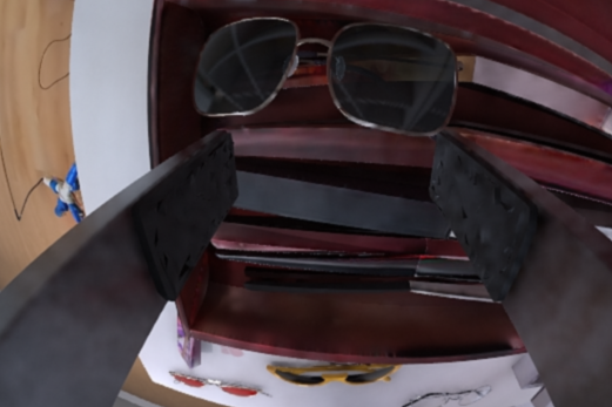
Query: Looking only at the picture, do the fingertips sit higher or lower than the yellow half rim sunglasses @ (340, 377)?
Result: The fingertips are higher in the picture.
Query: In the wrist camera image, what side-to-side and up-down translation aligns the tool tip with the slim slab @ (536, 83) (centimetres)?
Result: Go 11.1 centimeters to the right and 3.1 centimeters up.
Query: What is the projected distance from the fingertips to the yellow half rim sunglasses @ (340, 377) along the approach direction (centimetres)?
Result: Approx. 6.6 centimeters.
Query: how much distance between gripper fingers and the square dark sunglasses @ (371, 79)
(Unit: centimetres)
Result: The square dark sunglasses @ (371, 79) are 4.6 centimeters away.
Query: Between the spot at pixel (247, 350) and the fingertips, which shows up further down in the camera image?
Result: In the camera image, the spot at pixel (247, 350) appears further down.
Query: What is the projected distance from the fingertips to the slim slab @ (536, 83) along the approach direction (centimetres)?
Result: Around 5.2 centimeters to go.
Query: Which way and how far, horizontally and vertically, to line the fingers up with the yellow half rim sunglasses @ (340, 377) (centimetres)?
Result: Move 0.9 centimeters to the right and 24.9 centimeters down.
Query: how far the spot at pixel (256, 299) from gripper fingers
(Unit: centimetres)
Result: approx 15.7 centimeters
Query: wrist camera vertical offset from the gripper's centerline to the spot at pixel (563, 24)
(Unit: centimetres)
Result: Move 6.1 centimeters up.
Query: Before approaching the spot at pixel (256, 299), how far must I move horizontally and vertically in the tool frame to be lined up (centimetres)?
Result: Aligning the claw with the spot at pixel (256, 299) in the end effector's frame takes 5.7 centimeters to the left and 13.1 centimeters down.
